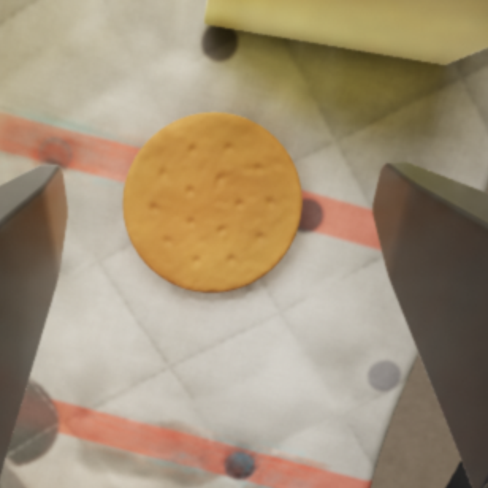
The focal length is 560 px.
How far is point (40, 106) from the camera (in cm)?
13.6
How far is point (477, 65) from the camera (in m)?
0.132
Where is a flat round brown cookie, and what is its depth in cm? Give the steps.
Position in the image: (206, 216)
Edge pixels: (148, 266), (277, 137)
Apparent size = sqrt((277 - 148)^2 + (266 - 137)^2) = 182 px
Real size ≈ 4.3 cm
Distance = focal length * real size / apparent size = 560 * 4.3 / 182 = 13.2 cm
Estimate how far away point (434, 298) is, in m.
0.084
